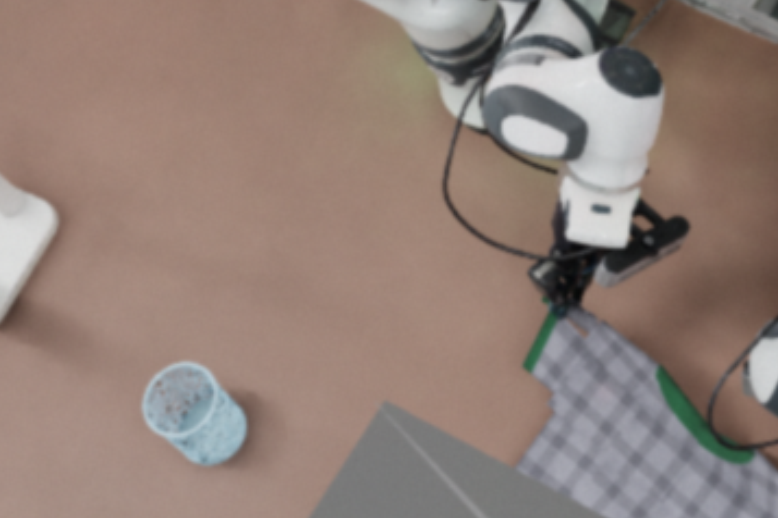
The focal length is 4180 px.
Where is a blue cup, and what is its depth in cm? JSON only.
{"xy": [208, 442], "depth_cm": 469.0}
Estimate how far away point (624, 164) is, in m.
4.281
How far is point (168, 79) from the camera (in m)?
4.904
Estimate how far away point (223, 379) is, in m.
4.720
